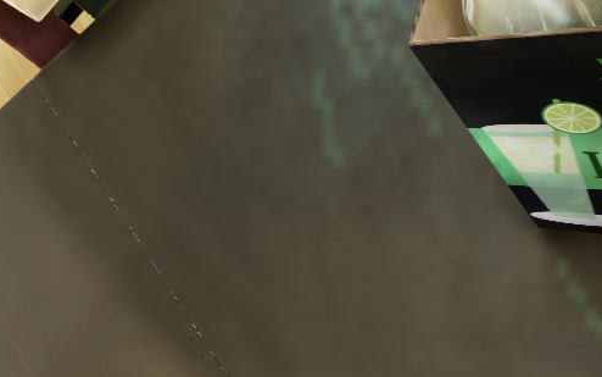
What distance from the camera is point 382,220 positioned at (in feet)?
1.007

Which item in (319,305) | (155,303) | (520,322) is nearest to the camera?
(520,322)

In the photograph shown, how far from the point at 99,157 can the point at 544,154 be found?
0.842ft

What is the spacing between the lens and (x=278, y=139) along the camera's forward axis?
35.5 cm

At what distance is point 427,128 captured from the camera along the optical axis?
31.6 cm

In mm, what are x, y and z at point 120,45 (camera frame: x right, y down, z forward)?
(-98, -78, 448)

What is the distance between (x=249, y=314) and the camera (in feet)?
1.047

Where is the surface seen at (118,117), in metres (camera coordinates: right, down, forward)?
(-0.091, -0.036, 0.419)

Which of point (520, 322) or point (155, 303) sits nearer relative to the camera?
point (520, 322)

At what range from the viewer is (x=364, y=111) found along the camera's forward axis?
337mm

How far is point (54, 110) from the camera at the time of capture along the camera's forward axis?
1.475 feet

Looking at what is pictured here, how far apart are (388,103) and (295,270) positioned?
0.080 m

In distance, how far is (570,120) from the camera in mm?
196

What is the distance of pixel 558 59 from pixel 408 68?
16.4 centimetres

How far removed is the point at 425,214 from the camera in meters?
0.298

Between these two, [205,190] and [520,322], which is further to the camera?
[205,190]

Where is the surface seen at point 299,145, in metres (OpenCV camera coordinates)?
(0.000, -0.019, 0.347)

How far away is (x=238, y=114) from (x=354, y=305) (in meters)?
0.122

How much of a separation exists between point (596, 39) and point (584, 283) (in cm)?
11.5

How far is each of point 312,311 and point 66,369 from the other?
11.8 cm

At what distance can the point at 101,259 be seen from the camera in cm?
37.6

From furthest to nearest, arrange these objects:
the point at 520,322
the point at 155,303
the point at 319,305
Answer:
the point at 155,303 > the point at 319,305 > the point at 520,322
